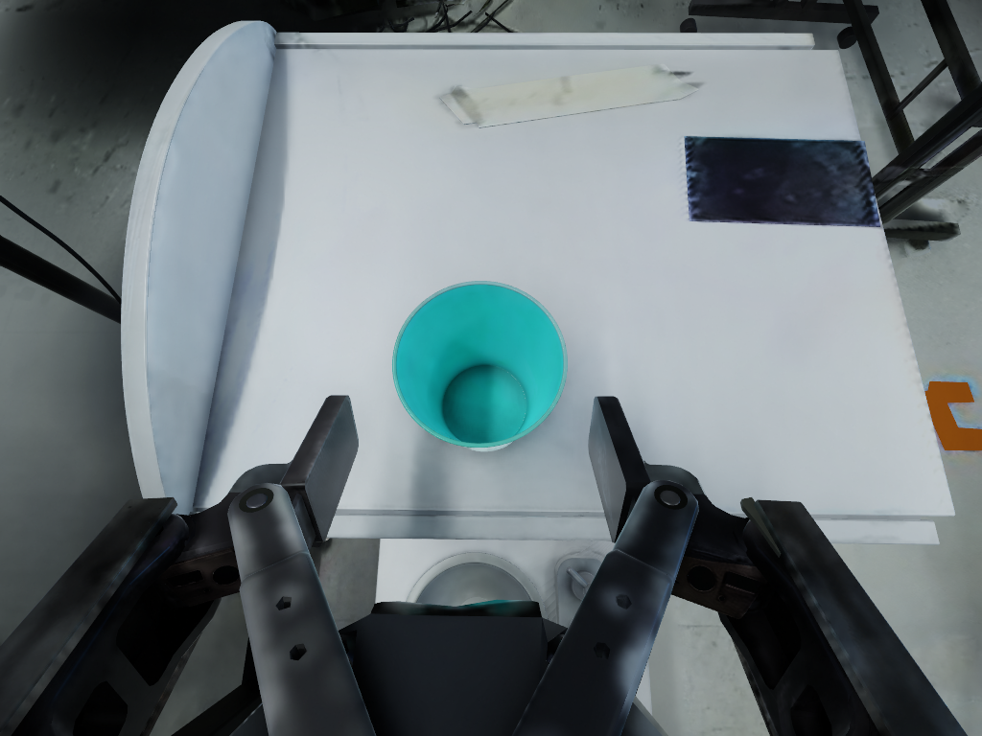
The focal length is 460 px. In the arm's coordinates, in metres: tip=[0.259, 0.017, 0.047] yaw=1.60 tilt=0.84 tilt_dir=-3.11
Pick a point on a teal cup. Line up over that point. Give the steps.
Teal cup: at (473, 381)
Going straight down, the gripper lands at: (479, 424)
Error right in the picture ≈ -0.002 m
Error up in the picture ≈ 0.018 m
Picture right, in the arm's axes = (cos(yaw), sin(yaw)) = (cos(1.60), sin(1.60)) = (-0.029, 1.000)
Picture up, in the arm's axes = (-sin(yaw), cos(yaw)) = (-1.000, -0.029)
Move = error right * picture right + error up * picture up = -0.002 * (-0.029, 1.000) + 0.018 * (-1.000, -0.029) = (-0.018, -0.003) m
New position = tip + move = (0.259, 0.017) + (-0.018, -0.003) = (0.241, 0.014) m
Length of the move = sqrt((-0.018)^2 + (-0.003)^2) = 0.018 m
Lined up before the move (within 0.02 m)? 0.018 < 0.02, so yes
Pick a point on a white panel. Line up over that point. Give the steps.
White panel: at (219, 135)
Going straight down, the gripper lands at: (479, 424)
Error right in the picture ≈ -0.112 m
Error up in the picture ≈ 0.121 m
Picture right, in the arm's axes = (cos(yaw), sin(yaw)) = (cos(1.60), sin(1.60)) = (-0.029, 1.000)
Picture up, in the arm's axes = (-sin(yaw), cos(yaw)) = (-1.000, -0.029)
Move = error right * picture right + error up * picture up = -0.112 * (-0.029, 1.000) + 0.121 * (-1.000, -0.029) = (-0.118, -0.116) m
New position = tip + move = (0.259, 0.017) + (-0.118, -0.116) = (0.141, -0.099) m
Length of the move = sqrt((-0.118)^2 + (-0.116)^2) = 0.165 m
Lined up before the move (within 0.02 m)? 0.165 >= 0.02, so no
